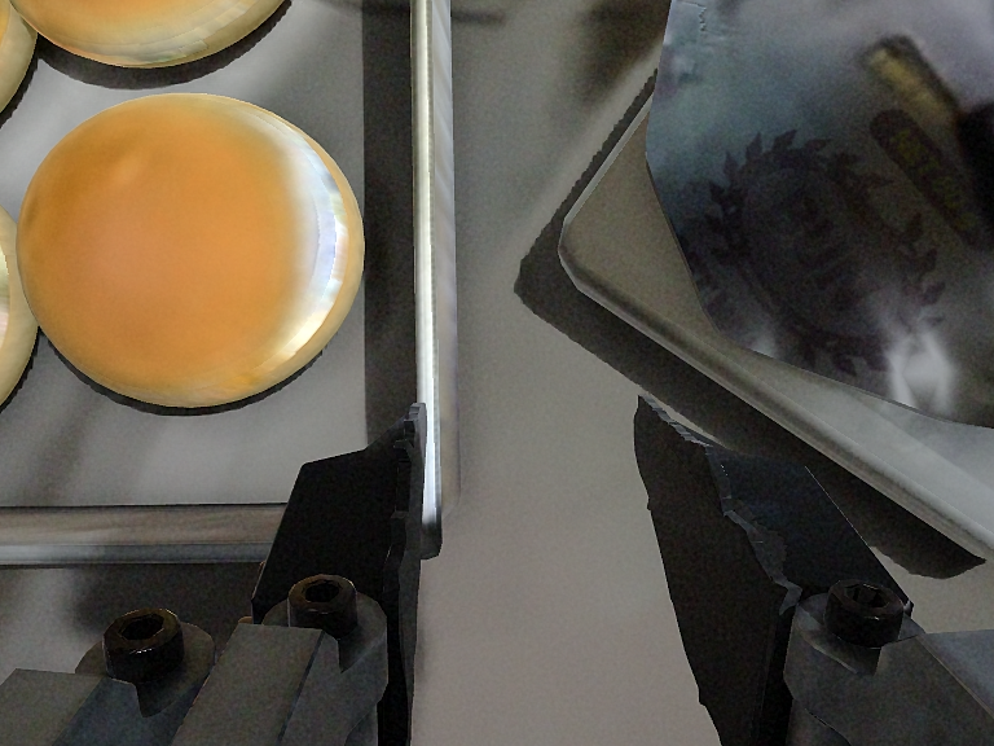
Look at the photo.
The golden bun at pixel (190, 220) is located 6.4 inches from the end effector's fingertips.
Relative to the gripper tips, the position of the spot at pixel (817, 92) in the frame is higher.
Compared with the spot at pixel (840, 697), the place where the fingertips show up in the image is higher.
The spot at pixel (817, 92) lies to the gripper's right.
